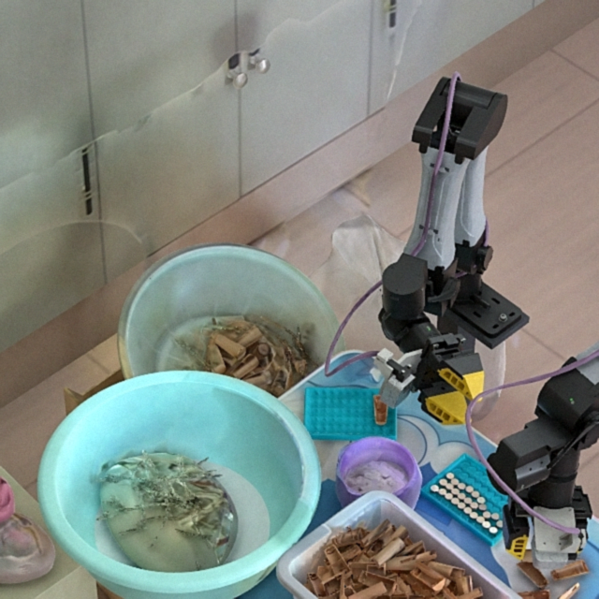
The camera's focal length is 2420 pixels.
what depth is the point at (325,242) at
Answer in metres. Digits only.
=> 4.42
How far off is the point at (420,208) from whoever took this picture in metres? Digits only.
=> 3.29
distance from camera to the point at (478,403) in metres? Digits only.
=> 3.97
whats closer to the camera the point at (58,518) or the point at (176,35)
=> point at (58,518)
What is the distance between the camera and the point at (489,65) in metres? Digits only.
=> 4.67
